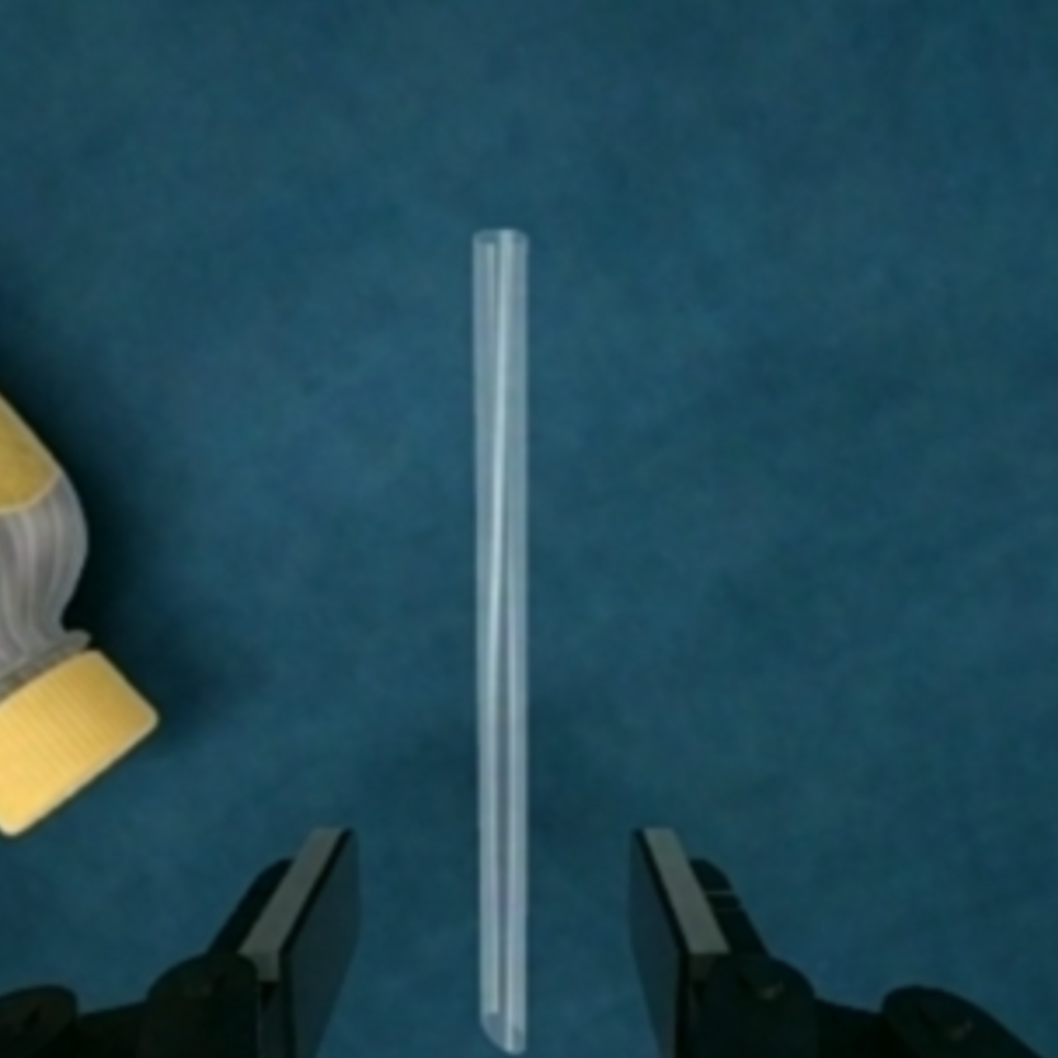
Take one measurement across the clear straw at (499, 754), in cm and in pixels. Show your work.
True span ≈ 17.9 cm
Edge pixels: (499, 230), (499, 1046)
Apparent span = 1046 − 230 = 816 px
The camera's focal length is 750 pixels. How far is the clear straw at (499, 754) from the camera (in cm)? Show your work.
Distance from the camera = focal length × true span / apparent span = 750 × 17.9 / 816 = 16.5 cm
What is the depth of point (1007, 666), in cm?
17.2
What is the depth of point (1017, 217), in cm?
15.5
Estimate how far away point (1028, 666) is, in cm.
17.2
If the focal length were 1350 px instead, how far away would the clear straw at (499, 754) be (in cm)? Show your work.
Distance from the camera = focal length × true span / apparent span = 1350 × 17.9 / 816 = 29.6 cm
